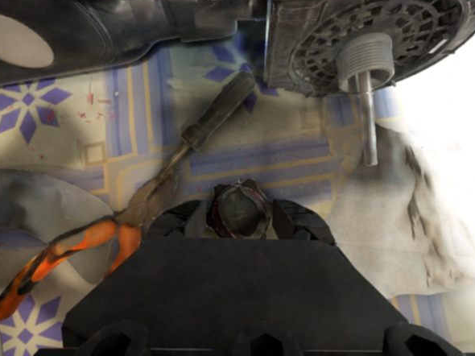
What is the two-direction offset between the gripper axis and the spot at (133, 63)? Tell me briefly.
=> Shift 11.7cm left and 14.8cm up.
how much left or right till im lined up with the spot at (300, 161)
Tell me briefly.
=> It's 6.4cm right.
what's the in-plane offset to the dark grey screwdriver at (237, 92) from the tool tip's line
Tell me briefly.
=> Correction is 0.1cm left and 11.1cm up.
